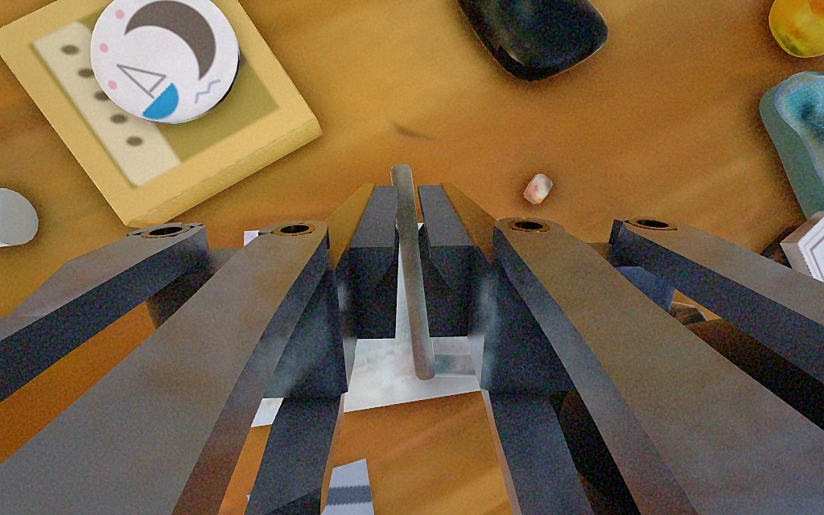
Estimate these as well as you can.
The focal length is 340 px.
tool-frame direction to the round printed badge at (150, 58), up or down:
Up
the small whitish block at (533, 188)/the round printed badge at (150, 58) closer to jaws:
The small whitish block
